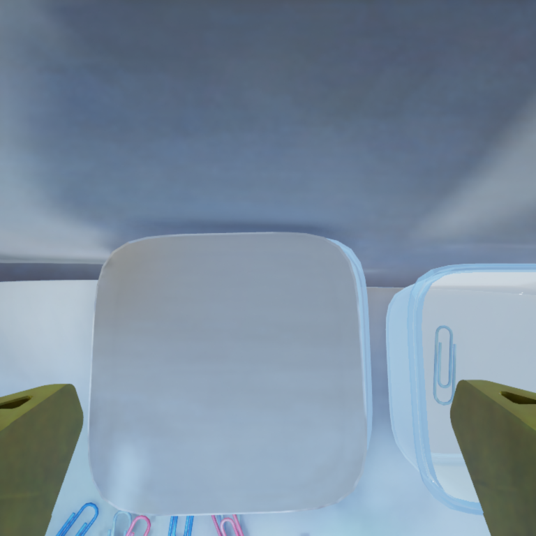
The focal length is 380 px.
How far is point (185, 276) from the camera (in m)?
0.115
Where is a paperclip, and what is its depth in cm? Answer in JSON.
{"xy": [450, 331], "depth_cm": 15.4}
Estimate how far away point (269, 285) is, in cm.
11.5
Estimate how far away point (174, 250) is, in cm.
11.6
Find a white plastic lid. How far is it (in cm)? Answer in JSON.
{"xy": [281, 406], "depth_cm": 10.9}
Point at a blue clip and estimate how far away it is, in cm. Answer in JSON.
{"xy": [95, 511], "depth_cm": 14.4}
